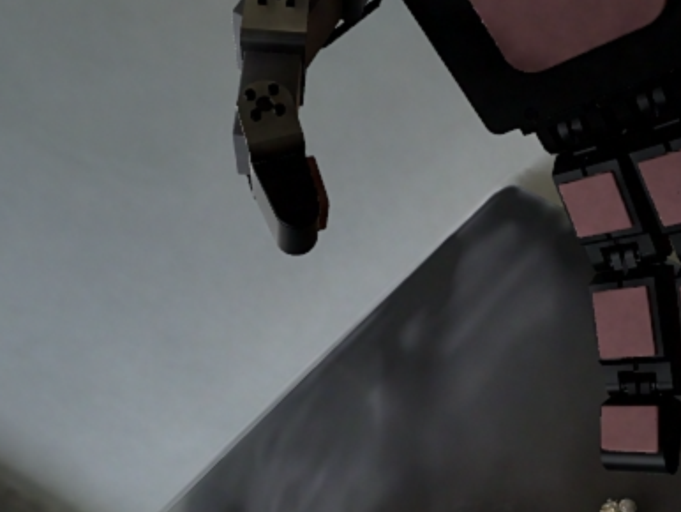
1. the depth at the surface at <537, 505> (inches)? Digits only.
16.4
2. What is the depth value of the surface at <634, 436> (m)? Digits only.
0.302
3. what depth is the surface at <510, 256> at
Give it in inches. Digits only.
23.0
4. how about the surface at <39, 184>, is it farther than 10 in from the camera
yep
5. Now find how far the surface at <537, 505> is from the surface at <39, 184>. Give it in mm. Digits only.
437
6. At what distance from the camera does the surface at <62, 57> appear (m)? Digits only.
0.539
